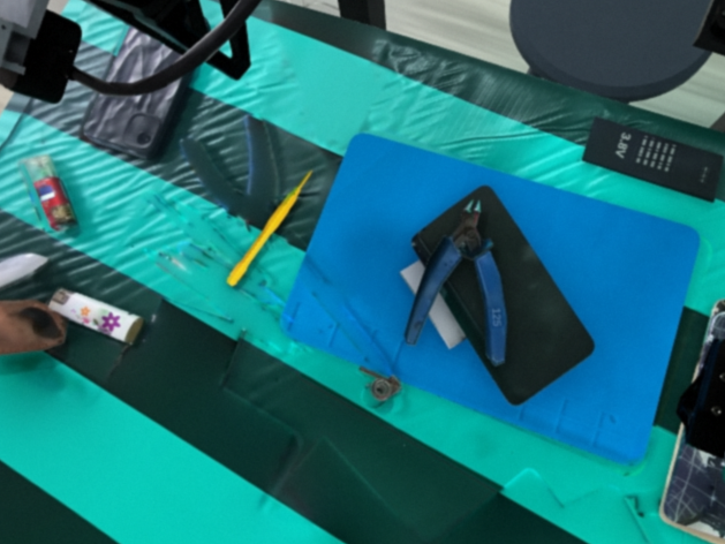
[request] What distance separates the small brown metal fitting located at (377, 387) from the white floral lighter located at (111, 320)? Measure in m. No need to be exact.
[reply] 0.23m
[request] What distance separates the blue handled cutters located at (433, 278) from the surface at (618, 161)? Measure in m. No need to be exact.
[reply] 0.19m
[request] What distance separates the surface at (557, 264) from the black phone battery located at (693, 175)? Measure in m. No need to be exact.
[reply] 0.13m
